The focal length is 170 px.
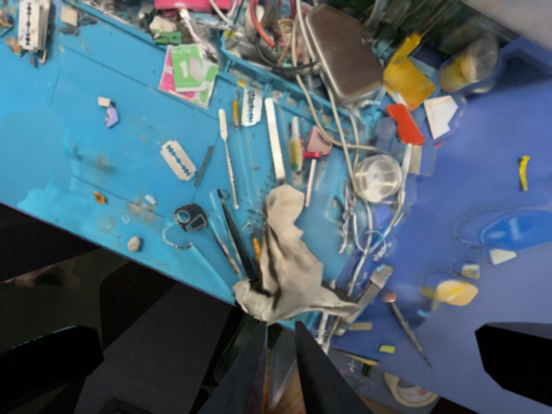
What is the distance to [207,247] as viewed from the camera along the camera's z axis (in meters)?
0.187

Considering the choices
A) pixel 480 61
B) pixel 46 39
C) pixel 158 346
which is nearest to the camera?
pixel 480 61

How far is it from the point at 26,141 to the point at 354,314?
0.402 metres

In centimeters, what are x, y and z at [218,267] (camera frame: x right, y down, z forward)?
(-6.5, 6.9, 19.0)

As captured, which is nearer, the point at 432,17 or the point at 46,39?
the point at 432,17

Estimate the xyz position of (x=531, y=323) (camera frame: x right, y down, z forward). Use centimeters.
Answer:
(1.6, 0.7, 1.0)

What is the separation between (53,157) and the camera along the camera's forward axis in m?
0.179

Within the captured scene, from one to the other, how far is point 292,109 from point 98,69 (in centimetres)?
19.9

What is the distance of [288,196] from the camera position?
15.7 centimetres

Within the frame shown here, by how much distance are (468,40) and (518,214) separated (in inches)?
6.41

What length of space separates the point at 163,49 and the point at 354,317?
34.5cm

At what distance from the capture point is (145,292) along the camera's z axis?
526mm

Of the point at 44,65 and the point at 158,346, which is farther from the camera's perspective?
the point at 158,346

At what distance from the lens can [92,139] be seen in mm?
176

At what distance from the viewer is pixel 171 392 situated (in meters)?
0.218

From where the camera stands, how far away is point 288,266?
15.0cm

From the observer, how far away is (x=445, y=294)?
0.172 m

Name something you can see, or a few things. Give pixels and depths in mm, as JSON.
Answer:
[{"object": "blue mat", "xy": [53, 103], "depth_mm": 172}, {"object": "razor blade", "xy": [22, 34], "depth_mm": 157}, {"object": "white cables", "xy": [369, 220], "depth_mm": 174}]
